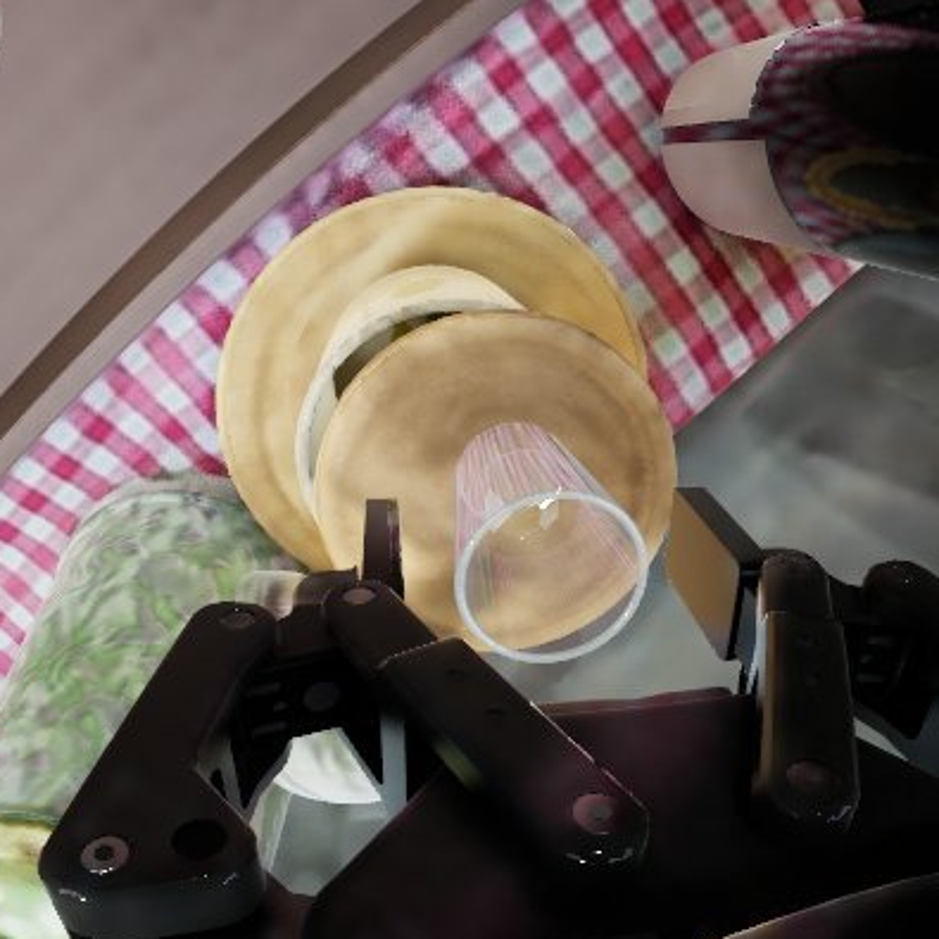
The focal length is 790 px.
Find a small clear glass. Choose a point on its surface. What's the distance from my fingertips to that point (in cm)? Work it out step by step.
Where the fingertips would meet: pixel (535, 524), depth ≈ 17.2 cm
Small clear glass: pixel (552, 550), depth ≈ 18.8 cm
Ahead = object depth - fingertip depth = 18.8 - 17.2 = 1.6 cm
Right of the fingertips ≈ 0.8 cm
Down from the fingertips ≈ 0.8 cm
Straight-line distance = √(ahead² + right² + down²) = √(1.6² + 0.8² + 0.8²) = 2.0 cm
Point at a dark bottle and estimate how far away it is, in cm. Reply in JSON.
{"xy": [778, 141], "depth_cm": 18.2}
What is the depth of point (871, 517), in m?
0.200
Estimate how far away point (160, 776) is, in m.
0.083
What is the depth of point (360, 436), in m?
0.201
